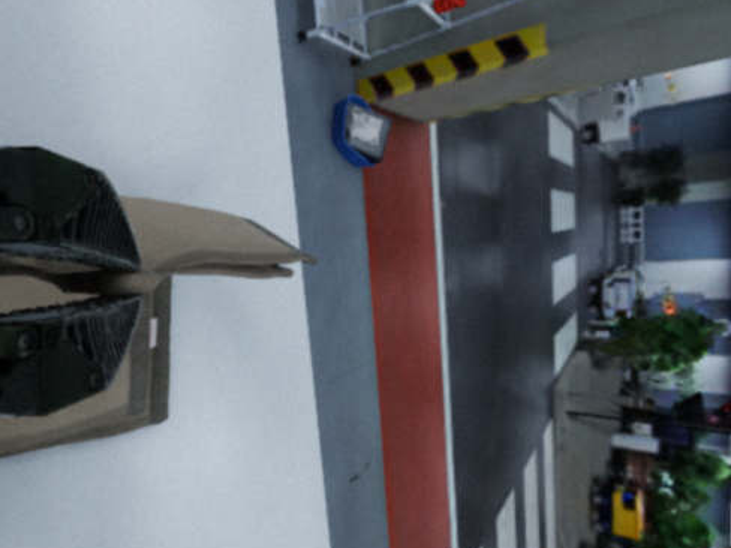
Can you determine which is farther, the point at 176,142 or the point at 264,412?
the point at 264,412

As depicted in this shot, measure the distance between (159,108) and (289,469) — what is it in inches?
15.93

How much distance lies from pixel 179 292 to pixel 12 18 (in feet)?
0.746

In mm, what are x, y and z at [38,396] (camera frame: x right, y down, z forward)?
(-84, 31, 112)

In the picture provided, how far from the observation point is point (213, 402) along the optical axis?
0.443m

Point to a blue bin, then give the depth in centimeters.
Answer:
[337,117], 202.1 centimeters

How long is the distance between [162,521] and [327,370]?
1587 millimetres

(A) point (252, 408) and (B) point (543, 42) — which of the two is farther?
(B) point (543, 42)

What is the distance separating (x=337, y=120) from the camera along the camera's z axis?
2.017 meters

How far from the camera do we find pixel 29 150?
4.49 inches

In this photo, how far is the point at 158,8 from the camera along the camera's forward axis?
0.404 meters

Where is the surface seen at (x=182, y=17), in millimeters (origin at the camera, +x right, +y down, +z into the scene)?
(-171, -231, 426)

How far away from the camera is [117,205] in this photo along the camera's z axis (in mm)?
160

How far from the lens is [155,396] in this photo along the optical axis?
38.2cm

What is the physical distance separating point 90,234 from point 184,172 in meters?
0.306

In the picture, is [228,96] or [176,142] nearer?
[176,142]

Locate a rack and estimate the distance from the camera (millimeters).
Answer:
(348,21), 1771 millimeters

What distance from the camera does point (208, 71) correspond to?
451 mm

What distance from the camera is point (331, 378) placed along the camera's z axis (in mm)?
1992
